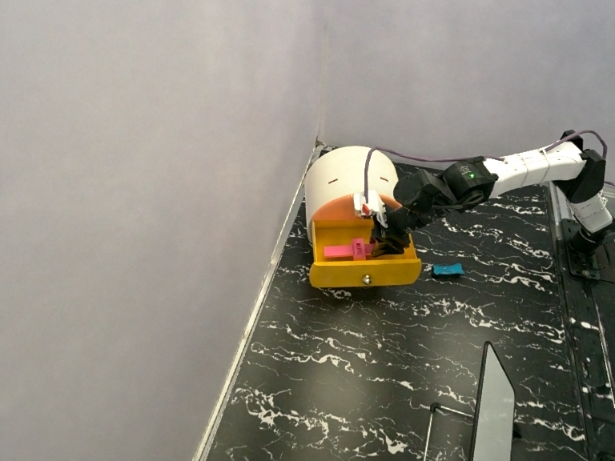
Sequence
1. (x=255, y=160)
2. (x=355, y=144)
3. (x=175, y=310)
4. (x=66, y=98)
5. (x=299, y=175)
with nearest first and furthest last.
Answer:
(x=66, y=98)
(x=175, y=310)
(x=255, y=160)
(x=299, y=175)
(x=355, y=144)

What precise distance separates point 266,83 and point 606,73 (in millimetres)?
839

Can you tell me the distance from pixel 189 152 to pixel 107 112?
16.3cm

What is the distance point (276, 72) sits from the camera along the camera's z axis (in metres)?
0.833

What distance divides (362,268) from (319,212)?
15.6cm

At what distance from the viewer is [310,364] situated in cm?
86.3

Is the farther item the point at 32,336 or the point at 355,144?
the point at 355,144

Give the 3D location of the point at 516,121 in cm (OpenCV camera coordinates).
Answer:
(58.8, -30.8, 111.2)

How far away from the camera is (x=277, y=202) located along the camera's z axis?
42.23 inches

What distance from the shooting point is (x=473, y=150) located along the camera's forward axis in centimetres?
121.3

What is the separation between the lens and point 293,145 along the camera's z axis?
1.106 metres

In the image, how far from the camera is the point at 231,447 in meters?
0.757

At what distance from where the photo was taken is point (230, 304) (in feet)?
2.623

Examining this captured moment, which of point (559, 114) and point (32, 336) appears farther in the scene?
point (559, 114)

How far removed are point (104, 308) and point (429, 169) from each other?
110.3 cm

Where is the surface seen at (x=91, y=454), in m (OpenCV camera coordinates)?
(-0.237, 0.246, 0.434)

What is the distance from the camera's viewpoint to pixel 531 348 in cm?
89.2
